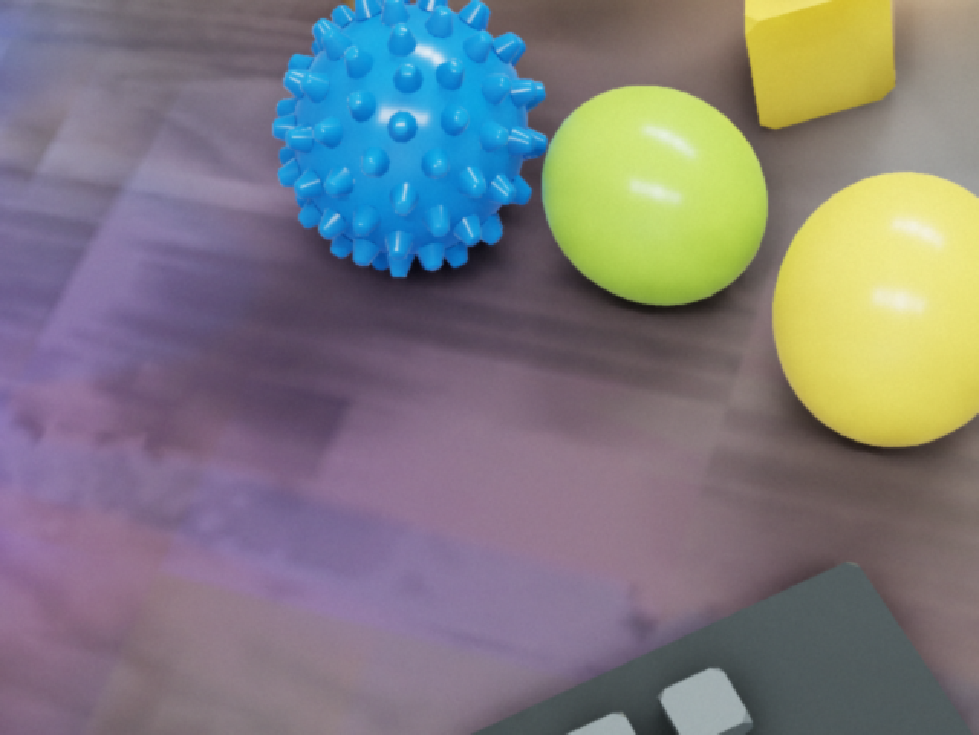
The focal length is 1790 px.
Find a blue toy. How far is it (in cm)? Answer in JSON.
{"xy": [386, 83], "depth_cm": 35.1}
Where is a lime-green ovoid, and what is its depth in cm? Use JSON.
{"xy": [664, 210], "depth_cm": 34.1}
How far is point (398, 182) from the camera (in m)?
0.354
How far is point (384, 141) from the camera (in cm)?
35.1
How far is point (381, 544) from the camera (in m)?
0.359
